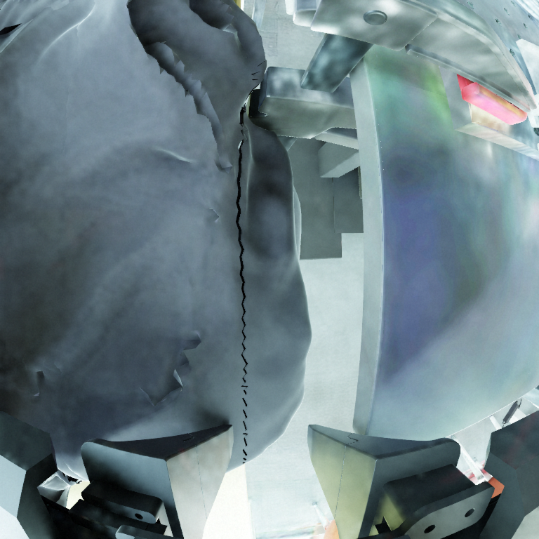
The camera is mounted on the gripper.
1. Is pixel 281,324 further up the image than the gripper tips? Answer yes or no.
Yes.
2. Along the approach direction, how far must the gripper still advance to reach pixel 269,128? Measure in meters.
Approx. 0.017 m.
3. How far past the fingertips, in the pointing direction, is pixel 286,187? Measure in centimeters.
Approx. 1.4 cm.
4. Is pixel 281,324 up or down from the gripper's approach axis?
Up.
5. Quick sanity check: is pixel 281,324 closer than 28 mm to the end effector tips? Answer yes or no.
No.
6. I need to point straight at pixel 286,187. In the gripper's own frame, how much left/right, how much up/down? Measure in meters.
0.009 m right, then 0.128 m up.
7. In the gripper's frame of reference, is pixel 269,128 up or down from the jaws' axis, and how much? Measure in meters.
0.169 m up.
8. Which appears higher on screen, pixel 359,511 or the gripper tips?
The gripper tips.
